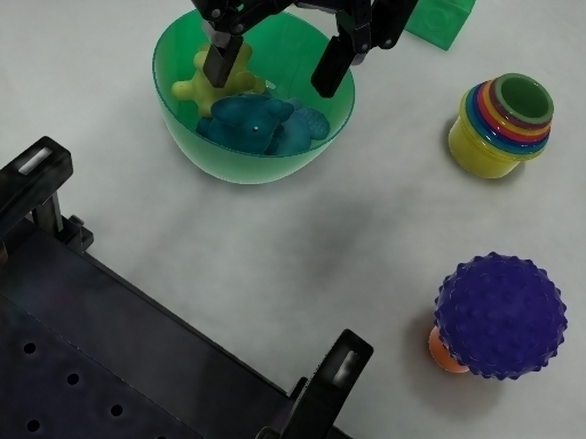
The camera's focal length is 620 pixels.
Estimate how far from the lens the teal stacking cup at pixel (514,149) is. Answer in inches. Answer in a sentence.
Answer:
The range from the camera to the teal stacking cup at pixel (514,149) is 20.7 inches.
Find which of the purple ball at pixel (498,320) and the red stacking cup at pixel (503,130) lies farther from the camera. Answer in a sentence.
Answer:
Comparing how far the purple ball at pixel (498,320) and the red stacking cup at pixel (503,130) are from the camera, the farther is the red stacking cup.
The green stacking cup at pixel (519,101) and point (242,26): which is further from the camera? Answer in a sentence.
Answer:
Seen from the camera, of the green stacking cup at pixel (519,101) and point (242,26) the further one is the green stacking cup at pixel (519,101).
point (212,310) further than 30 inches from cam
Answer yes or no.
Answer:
no
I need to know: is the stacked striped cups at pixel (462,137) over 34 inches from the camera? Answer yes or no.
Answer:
no
